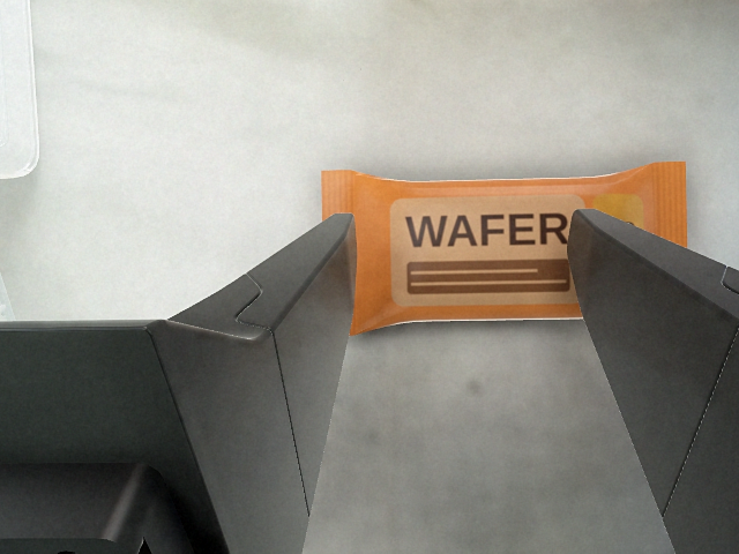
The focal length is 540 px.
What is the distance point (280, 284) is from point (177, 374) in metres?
0.033

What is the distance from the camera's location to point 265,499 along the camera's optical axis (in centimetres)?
6.5

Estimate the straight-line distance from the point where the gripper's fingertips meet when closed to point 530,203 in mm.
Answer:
30

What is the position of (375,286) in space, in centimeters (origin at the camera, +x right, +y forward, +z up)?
(0.2, 13.8, -0.2)

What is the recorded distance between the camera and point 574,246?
0.349 ft

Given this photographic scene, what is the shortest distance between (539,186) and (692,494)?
8.1cm

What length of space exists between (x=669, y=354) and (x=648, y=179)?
0.251 ft

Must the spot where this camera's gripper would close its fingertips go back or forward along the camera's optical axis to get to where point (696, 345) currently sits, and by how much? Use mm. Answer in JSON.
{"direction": "back", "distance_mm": 45}

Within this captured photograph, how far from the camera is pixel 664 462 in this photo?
78mm

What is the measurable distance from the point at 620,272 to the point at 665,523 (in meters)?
0.039

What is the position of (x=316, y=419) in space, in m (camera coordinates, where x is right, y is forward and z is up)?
(-0.008, 0.085, -0.022)

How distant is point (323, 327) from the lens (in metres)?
0.086

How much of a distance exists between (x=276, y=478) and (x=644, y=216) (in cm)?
11.2

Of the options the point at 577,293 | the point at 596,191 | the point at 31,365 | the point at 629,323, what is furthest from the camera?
the point at 596,191

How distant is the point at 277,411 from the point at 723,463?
5.5 cm

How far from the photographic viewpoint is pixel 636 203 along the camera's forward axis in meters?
0.133

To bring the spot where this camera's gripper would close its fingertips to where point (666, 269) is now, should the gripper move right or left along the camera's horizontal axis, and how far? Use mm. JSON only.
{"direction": "right", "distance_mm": 23}

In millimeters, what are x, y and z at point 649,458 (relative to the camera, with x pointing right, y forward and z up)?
(44, 82, -28)

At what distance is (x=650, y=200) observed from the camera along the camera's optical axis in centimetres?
13.5

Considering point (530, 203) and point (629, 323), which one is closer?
point (629, 323)

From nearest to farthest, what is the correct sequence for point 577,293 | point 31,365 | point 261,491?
1. point 31,365
2. point 261,491
3. point 577,293

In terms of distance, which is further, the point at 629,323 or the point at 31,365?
the point at 629,323

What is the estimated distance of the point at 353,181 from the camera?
143 mm

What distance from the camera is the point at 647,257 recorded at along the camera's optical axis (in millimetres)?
80

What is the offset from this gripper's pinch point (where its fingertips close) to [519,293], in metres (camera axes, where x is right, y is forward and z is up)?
(0.018, 0.020, -0.013)

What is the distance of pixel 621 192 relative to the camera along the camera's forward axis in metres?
0.132

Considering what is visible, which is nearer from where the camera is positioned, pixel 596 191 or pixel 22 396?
pixel 22 396
